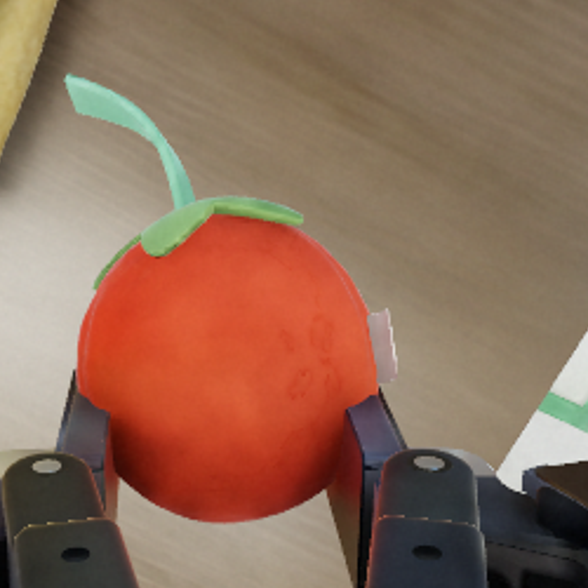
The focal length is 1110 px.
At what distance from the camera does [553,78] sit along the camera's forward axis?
27.5 centimetres

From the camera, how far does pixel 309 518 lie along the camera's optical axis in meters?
0.303

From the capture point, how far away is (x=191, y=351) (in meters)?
0.164

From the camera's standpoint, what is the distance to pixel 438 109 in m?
0.273

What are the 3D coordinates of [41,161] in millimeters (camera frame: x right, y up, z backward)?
(-61, 32, -265)

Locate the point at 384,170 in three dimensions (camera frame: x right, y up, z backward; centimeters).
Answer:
(2.2, 3.0, -27.6)

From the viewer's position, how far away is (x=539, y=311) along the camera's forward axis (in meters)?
0.293

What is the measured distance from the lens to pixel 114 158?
267 mm

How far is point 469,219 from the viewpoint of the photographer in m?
0.283

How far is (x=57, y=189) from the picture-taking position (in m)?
0.267

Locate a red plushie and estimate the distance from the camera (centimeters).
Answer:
[210,396], 16.4 centimeters
